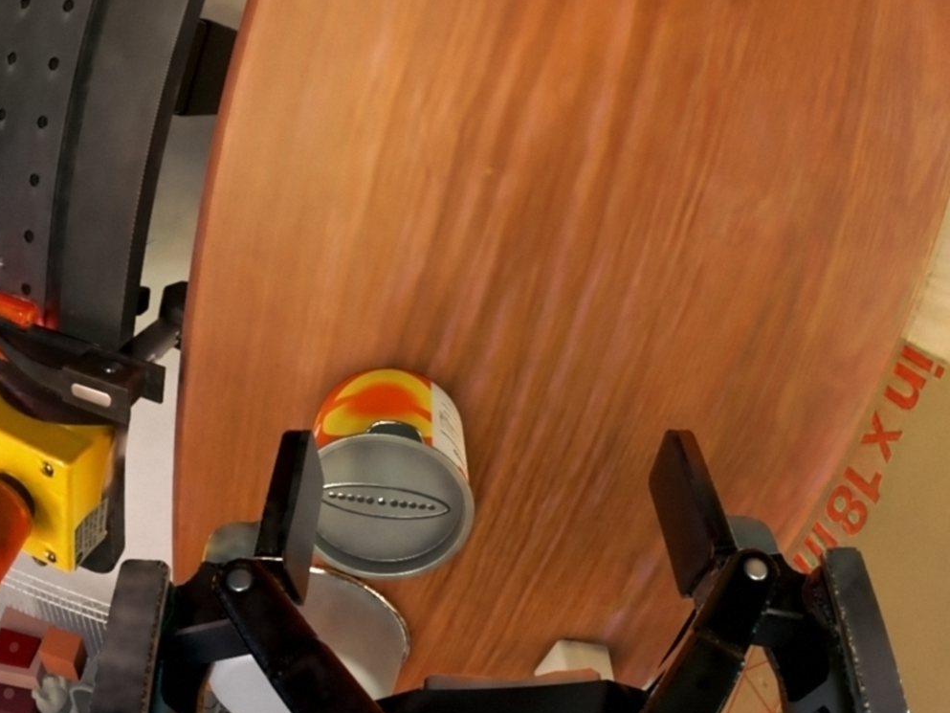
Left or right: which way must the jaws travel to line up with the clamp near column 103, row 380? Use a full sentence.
With respect to the fingers, the clamp near column 103, row 380 is located on the left.
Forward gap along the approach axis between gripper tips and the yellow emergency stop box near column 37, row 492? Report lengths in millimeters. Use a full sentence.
The remaining forward travel before the fingers are even with the yellow emergency stop box near column 37, row 492 is 12 mm.
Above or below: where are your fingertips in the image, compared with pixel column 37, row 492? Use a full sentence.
In the image, the fingertips are above pixel column 37, row 492.
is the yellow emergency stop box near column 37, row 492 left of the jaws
yes
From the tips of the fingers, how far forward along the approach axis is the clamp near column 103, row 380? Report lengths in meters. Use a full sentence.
Counting only the direction the gripper points, the clamp near column 103, row 380 is ahead of the jaw tips by 0.039 m.
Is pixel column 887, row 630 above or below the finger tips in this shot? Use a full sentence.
Pixel column 887, row 630 appears below the finger tips in the shot.
